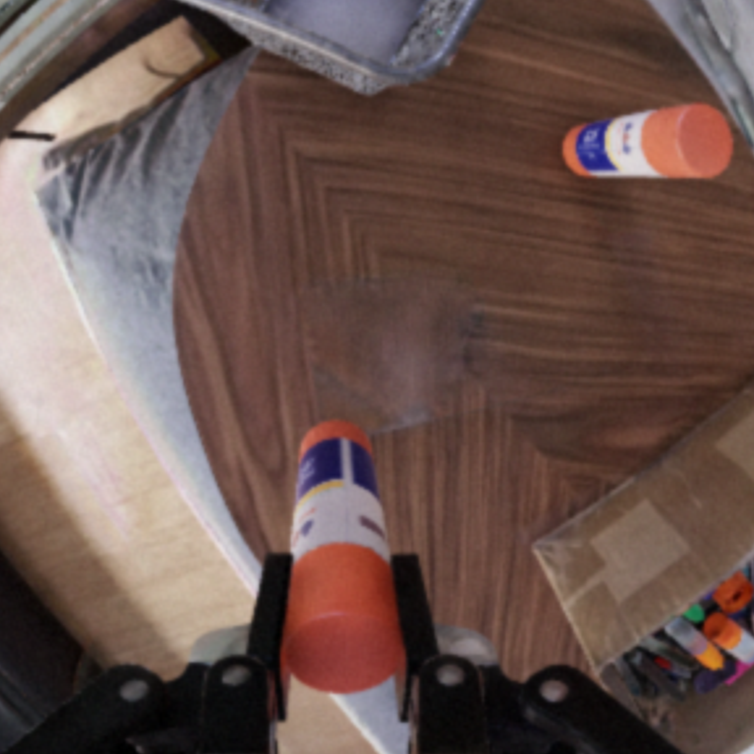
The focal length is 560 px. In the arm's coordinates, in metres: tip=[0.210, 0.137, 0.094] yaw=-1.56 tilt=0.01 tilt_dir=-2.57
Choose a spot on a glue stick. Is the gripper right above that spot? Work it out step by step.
Glue stick: pixel (344, 454)
Going straight down, the gripper lands at: (340, 472)
Offset right in the image ≈ 0.000 m
Offset up in the image ≈ 0.014 m
Image right, in the arm's axes = (cos(yaw), sin(yaw)) = (cos(-1.56), sin(-1.56)) = (0.011, -1.000)
Image up, in the arm's axes = (-sin(yaw), cos(yaw)) = (1.000, 0.011)
Move = offset right · image right + offset up · image up = 0.000 · (0.011, -1.000) + 0.014 · (1.000, 0.011) = (0.014, 0.000) m
New position = tip + move = (0.210, 0.137) + (0.014, 0.000) = (0.224, 0.137) m
Length of the move = √(0.014² + 0.000²) = 0.014 m
Lined up (within 0.02 m)? 0.014 < 0.02, so yes
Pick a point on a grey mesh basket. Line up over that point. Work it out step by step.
Grey mesh basket: pixel (399, 27)
Going straight down, the gripper lands at: (340, 472)
Offset right in the image ≈ 0.029 m
Offset up in the image ≈ 0.177 m
Image right, in the arm's axes = (cos(yaw), sin(yaw)) = (cos(-1.56), sin(-1.56)) = (0.011, -1.000)
Image up, in the arm's axes = (-sin(yaw), cos(yaw)) = (1.000, 0.011)
Move = offset right · image right + offset up · image up = 0.029 · (0.011, -1.000) + 0.177 · (1.000, 0.011) = (0.177, -0.027) m
New position = tip + move = (0.210, 0.137) + (0.177, -0.027) = (0.387, 0.110) m
Length of the move = √(0.177² + (-0.027)²) = 0.179 m
Lined up to begin with (within 0.02 m)? 0.179 ≥ 0.02, so no
